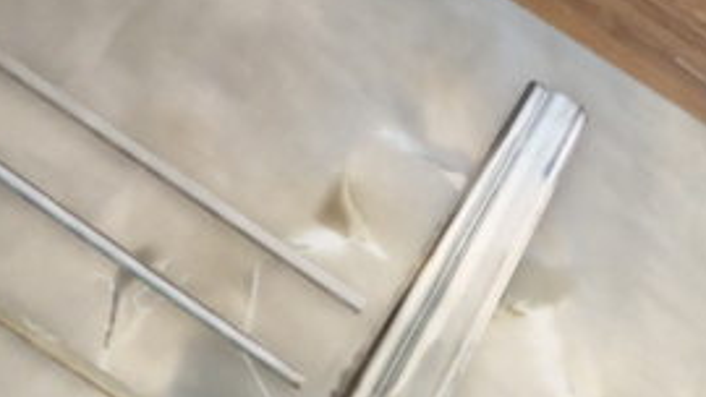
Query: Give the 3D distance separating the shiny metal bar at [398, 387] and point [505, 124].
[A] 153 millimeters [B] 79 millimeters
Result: [A]
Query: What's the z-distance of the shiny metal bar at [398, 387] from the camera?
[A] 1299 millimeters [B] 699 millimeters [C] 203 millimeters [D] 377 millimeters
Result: [D]
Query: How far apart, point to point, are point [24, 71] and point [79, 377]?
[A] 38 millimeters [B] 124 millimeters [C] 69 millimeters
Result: [B]
